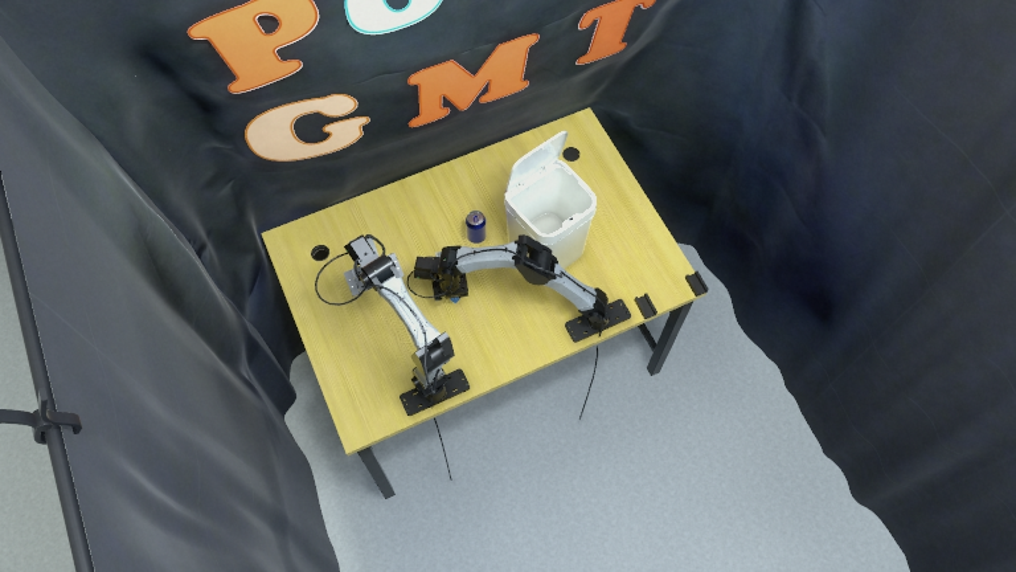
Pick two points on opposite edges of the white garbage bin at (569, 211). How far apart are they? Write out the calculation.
True size ≈ 26.6 cm
Opposite edges: (507, 182), (596, 209)
Size in pixels = √((596 - 507)² + (209 - 182)²) = 93 px
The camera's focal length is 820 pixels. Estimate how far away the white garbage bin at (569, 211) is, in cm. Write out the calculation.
Distance from the camera = focal length × true size / size in pixels = 820 × 26.6 / 93 = 234.5 cm
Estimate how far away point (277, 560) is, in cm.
198.4
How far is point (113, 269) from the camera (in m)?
1.604
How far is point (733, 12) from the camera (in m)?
2.466
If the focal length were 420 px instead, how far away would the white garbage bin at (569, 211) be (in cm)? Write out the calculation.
Distance from the camera = focal length × true size / size in pixels = 420 × 26.6 / 93 = 120.1 cm
